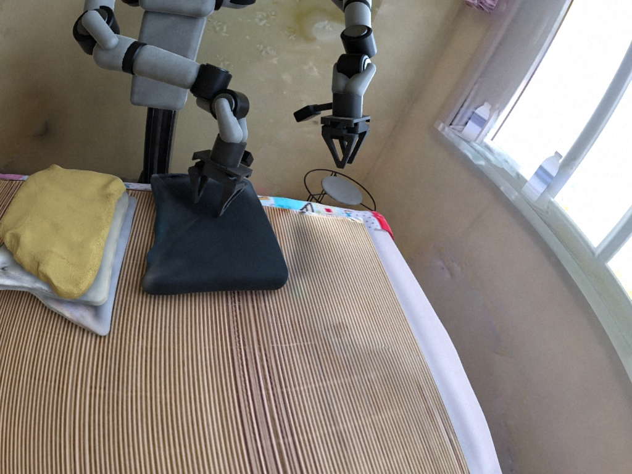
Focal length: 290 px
Work out how far the water bottle at (534, 189) is from the camera's viewpoint.
(a) 76.7 cm
(b) 323.5 cm
(c) 37.4 cm
(d) 157.5 cm
-> (a)
between the mustard yellow folded garment at (77, 208) and the surface at (405, 342) which is further from camera
(a) the mustard yellow folded garment at (77, 208)
(b) the surface at (405, 342)
-> (b)
how far apart the water bottle at (534, 189) and the mustard yellow folded garment at (77, 208)
(a) 57.7 cm
(b) 175.0 cm
(c) 83.5 cm
(d) 120.9 cm
-> (d)
Report the depth value at the surface at (124, 436).
(a) 13.3 cm
(b) 25.8 cm
(c) 6.8 cm
(d) 3.5 cm
-> (b)
